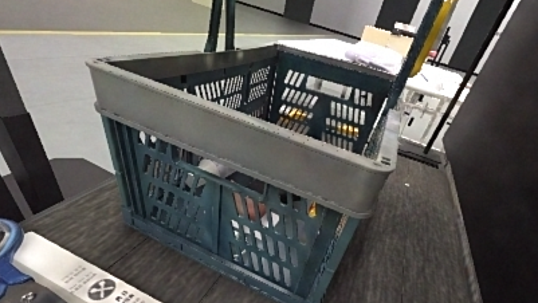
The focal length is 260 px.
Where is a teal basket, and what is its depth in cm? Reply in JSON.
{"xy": [209, 133], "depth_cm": 15.0}
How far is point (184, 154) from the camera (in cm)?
28.2
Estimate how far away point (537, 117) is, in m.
0.29
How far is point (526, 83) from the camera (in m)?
0.34
